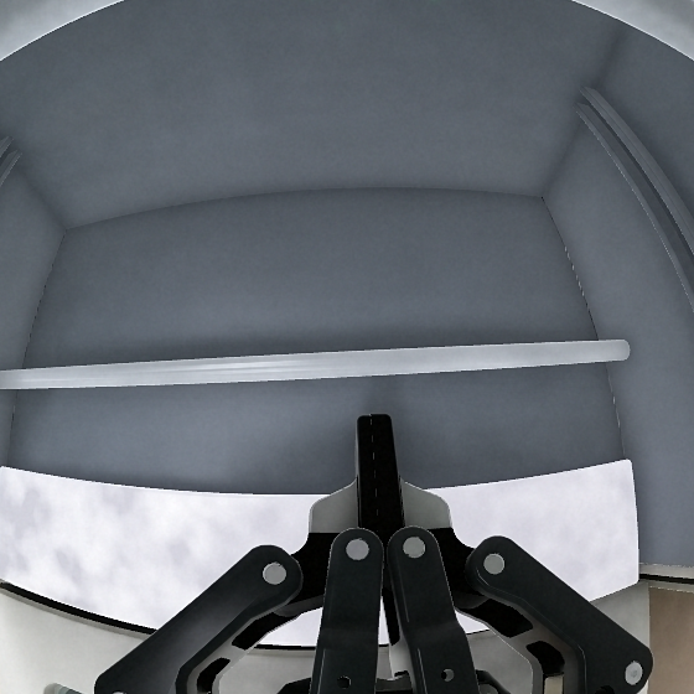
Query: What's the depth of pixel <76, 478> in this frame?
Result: 114 mm
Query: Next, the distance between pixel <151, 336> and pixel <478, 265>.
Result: 142 mm
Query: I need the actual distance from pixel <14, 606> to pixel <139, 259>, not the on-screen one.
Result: 179 mm
